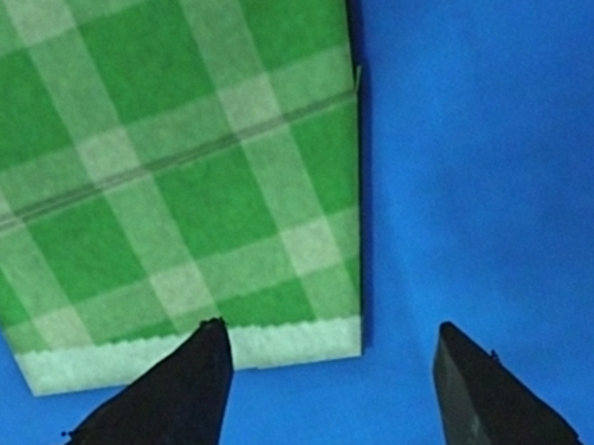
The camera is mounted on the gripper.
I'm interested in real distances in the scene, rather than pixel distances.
Question: Please estimate how far the spot at 301,100 lies from the spot at 56,229.
Answer: 79 mm

Question: What's the distance between the spot at 369,92 and the spot at 154,297?
Answer: 85 mm

Question: What depth would a depth sensor at the camera report for the spot at 118,51?
Answer: 147 mm

Question: dist the spot at 170,373 to the spot at 528,56?
Answer: 117 mm

Question: Compare the depth of the spot at 369,92 and the spot at 170,373; which is closer to the camera?
Answer: the spot at 170,373

Question: How far off is the spot at 56,229 from whoever took this picture?
Answer: 162 mm

Question: depth of the spot at 301,100
Answer: 145 mm

